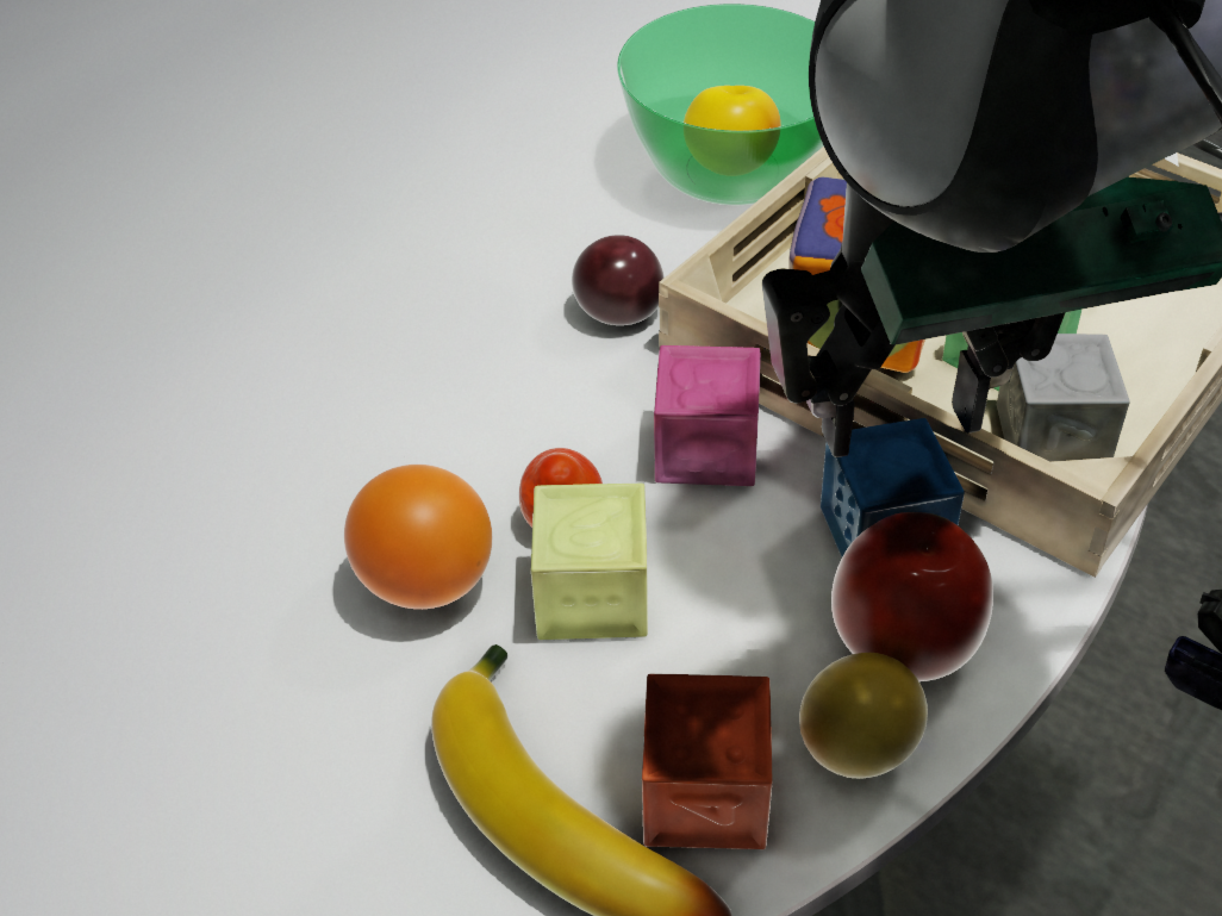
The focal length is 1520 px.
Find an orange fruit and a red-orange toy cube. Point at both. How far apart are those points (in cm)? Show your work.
Orange fruit: at (421, 531), depth ≈ 70.8 cm
Red-orange toy cube: at (725, 759), depth ≈ 63.6 cm
Gap across the image ≈ 16.7 cm
Depth gap = 70.8 − 63.6 = 7.2 cm
Straight-line distance = √(gap across the image² + depth gap²) = √(16.7² + 7.2²) = 18.2 cm
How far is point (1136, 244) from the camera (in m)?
0.556
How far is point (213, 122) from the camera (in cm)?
106.0
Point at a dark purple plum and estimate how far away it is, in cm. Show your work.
Pixel: (625, 287)
Opposite edges: (618, 234), (618, 324)
Size in pixels = 324 − 234 = 90 px
Actual size ≈ 5.3 cm
Distance from the camera = focal length × actual size ÷ size in pixels = 1520 × 5.3 ÷ 90 = 89.5 cm
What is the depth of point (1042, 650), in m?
0.740
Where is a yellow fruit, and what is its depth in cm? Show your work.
Pixel: (854, 740)
Opposite edges: (805, 744), (921, 686)
Size in pixels = √((921 − 805)² + (744 − 686)²) = 130 px
Actual size ≈ 5.8 cm
Distance from the camera = focal length × actual size ÷ size in pixels = 1520 × 5.8 ÷ 130 = 67.8 cm
